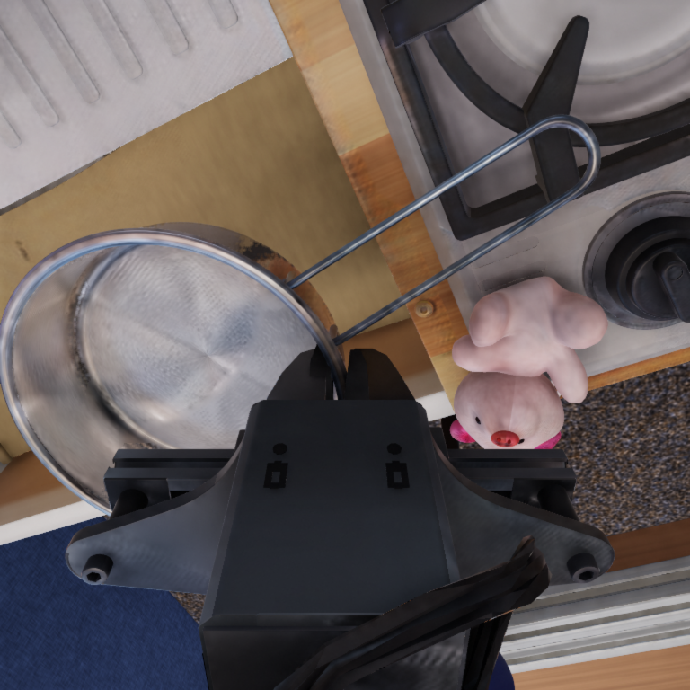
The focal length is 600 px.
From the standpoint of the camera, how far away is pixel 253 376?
186 mm

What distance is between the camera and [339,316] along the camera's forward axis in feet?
1.122

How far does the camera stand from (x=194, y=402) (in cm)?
19.3

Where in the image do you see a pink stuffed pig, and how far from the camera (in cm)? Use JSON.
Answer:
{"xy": [531, 405], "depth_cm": 20.0}

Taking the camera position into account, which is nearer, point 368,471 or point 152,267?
point 368,471

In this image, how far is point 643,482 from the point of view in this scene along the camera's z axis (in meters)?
0.943

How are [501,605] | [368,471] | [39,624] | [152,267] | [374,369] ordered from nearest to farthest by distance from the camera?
[501,605] < [368,471] < [374,369] < [152,267] < [39,624]

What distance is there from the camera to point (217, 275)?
17.1cm

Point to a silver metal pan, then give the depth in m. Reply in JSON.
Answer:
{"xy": [105, 313], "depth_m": 0.181}

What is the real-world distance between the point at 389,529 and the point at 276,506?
14mm

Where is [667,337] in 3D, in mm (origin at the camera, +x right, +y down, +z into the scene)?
(117, -3, 217)

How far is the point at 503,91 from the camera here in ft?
0.591

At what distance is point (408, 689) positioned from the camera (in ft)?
0.216

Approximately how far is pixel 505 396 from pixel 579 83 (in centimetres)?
9.9

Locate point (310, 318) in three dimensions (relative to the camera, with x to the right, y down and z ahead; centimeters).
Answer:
(-0.8, -0.6, 14.2)

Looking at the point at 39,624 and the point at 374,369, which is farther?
the point at 39,624

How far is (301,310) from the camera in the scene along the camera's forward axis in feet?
0.463

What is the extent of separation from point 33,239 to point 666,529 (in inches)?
15.00

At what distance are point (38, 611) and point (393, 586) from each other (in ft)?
3.294
